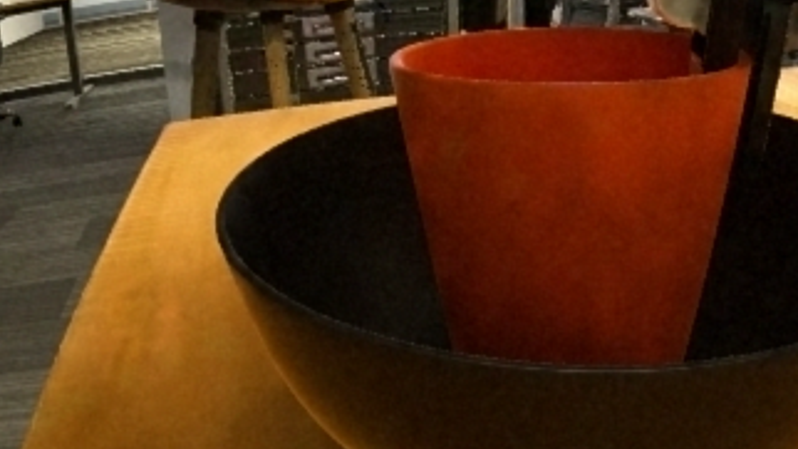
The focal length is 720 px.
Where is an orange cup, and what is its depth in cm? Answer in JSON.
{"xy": [596, 239], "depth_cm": 13.1}
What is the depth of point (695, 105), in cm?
12.3
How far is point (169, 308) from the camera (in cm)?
24.1
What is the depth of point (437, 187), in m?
0.14
